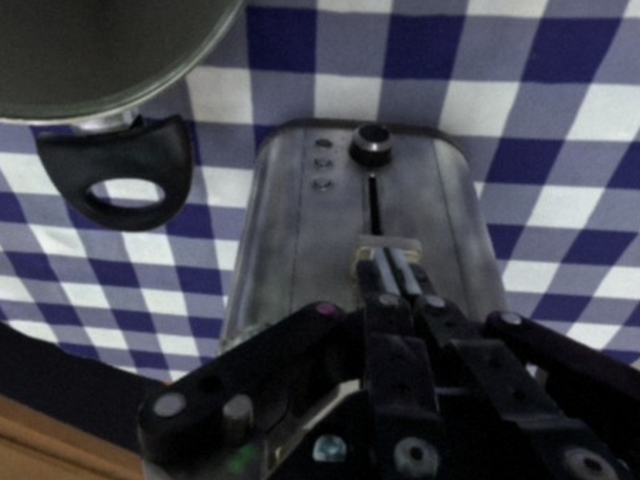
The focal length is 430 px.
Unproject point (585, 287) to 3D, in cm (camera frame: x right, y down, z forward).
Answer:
(23.7, 4.0, 41.2)

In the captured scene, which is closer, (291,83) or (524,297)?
(291,83)

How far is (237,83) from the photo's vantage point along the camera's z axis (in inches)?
11.03

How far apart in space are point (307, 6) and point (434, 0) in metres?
0.07

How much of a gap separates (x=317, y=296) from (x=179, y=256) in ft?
0.81

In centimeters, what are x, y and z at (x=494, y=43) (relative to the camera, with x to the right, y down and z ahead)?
(10.4, -11.9, 25.9)

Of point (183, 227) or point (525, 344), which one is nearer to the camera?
point (525, 344)

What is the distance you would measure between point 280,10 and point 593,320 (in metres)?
0.41

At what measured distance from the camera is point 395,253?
6.23 inches

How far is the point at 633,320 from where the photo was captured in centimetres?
44.2

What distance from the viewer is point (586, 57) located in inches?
10.42

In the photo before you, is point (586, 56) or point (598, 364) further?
point (586, 56)

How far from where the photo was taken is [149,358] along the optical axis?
0.54 meters

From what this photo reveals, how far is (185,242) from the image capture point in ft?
1.28

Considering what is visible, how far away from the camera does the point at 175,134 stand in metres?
0.20

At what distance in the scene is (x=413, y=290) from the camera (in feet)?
0.44

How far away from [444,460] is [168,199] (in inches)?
7.10
